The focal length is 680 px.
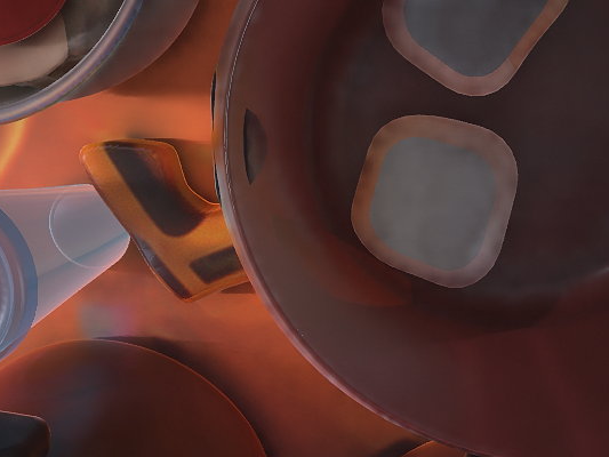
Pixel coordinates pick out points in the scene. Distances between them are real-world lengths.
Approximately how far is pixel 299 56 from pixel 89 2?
0.116 m

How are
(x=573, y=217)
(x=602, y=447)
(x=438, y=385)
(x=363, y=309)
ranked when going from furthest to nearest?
1. (x=573, y=217)
2. (x=363, y=309)
3. (x=438, y=385)
4. (x=602, y=447)

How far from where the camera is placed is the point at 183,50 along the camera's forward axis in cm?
44.2

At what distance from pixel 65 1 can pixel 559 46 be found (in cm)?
26.2

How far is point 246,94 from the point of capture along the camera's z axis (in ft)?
0.853

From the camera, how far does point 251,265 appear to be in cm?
25.4

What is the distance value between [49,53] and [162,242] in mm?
135

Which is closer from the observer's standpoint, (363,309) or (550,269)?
(363,309)

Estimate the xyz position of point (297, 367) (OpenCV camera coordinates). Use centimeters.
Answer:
(-0.5, 9.6, 46.9)

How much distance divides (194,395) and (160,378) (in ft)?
0.083

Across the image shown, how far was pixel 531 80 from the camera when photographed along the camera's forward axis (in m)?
0.372

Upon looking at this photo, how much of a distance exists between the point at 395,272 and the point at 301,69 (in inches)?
5.22

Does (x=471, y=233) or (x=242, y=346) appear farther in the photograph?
(x=242, y=346)

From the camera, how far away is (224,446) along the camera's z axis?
42.4 cm

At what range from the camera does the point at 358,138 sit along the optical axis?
396mm

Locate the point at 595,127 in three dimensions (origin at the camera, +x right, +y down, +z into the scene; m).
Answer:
(0.158, -0.055, 0.370)

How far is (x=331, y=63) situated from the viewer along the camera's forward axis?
1.249 feet

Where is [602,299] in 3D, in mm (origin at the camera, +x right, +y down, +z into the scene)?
(165, 40, 377)

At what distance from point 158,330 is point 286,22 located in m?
0.278

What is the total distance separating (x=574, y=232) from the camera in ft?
1.260

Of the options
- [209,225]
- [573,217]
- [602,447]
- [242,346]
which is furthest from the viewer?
[242,346]

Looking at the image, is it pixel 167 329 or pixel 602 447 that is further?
pixel 167 329

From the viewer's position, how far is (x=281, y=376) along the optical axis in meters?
0.473
